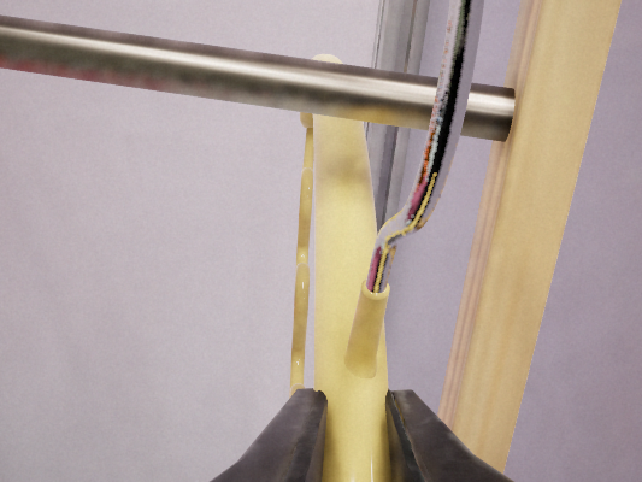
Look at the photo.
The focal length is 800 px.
range the yellow hanger @ <351, 301> to point <264, 457>	2 inches
range point <441, 410> to point <300, 280>	3 inches
range point <396, 95> to the wooden clothes rack @ <496, 325>	2 inches
range point <492, 294> to point <349, 456>	2 inches
viewer distance to the yellow hanger @ <351, 301>	5 inches
distance from camera to point <349, 456>	5 inches
viewer distance to the wooden clothes rack @ <496, 325>	6 inches
